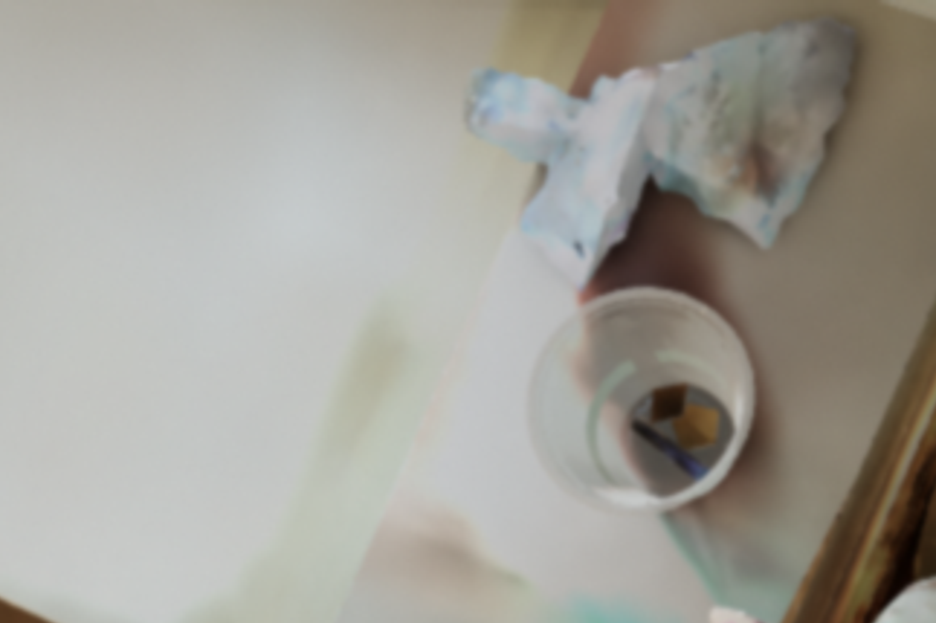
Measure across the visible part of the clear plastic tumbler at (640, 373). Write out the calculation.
Physical size ~ 9.3 cm
Edge pixels: (640, 287), (640, 515)
Apparent size = 515 - 287 = 228 px
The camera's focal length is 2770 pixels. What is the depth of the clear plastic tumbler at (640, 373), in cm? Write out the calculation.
Depth = focal length * physical size / apparent size = 2770 * 9.3 / 228 = 113.0 cm
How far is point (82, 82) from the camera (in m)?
1.581
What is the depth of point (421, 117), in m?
1.512
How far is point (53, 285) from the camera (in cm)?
157.3
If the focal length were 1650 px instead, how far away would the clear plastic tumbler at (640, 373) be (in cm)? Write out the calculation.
Depth = focal length * physical size / apparent size = 1650 * 9.3 / 228 = 67.3 cm
